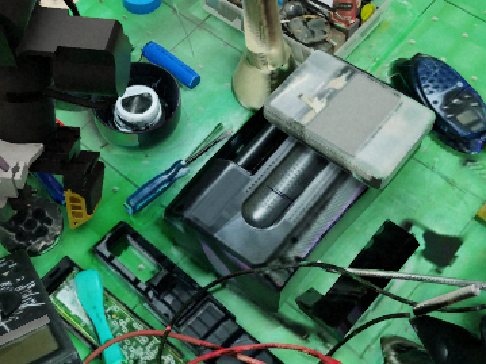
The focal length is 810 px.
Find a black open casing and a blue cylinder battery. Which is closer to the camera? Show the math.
Black open casing: at (175, 287), depth ~ 78.6 cm
Blue cylinder battery: at (178, 65), depth ~ 92.2 cm
Comparison: 78.6 < 92.2
Closer to the camera: black open casing
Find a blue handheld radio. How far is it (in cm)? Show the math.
Location: (474, 126)
Edge pixels: (409, 58), (483, 146)
Apparent span = sqrt((483 - 409)**2 + (146 - 58)**2) = 115 px
True span ~ 12.4 cm
Distance from the camera = focal length * true span / apparent span = 810 * 12.4 / 115 = 87.3 cm
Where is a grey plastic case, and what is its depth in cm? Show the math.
Location: (337, 122)
Edge pixels: (288, 76), (409, 154)
Apparent span = sqrt((409 - 288)**2 + (154 - 76)**2) = 144 px
True span ~ 14.0 cm
Distance from the camera = focal length * true span / apparent span = 810 * 14.0 / 144 = 78.8 cm
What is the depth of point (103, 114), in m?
0.906
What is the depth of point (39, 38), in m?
0.703
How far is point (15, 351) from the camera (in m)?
0.645
